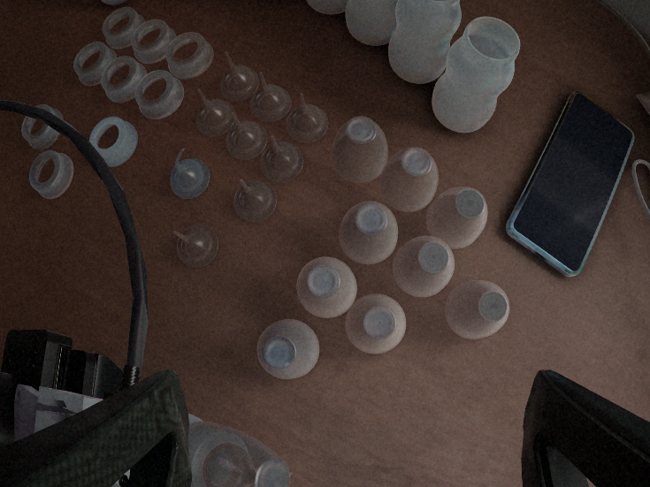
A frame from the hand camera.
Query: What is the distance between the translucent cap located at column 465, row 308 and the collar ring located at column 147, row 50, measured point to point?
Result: It comes to 350 mm.
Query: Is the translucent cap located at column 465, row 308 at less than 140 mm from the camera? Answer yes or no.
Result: No
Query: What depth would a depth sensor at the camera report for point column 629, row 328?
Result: I'd estimate 319 mm.
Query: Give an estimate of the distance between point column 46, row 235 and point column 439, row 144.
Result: I get 355 mm.
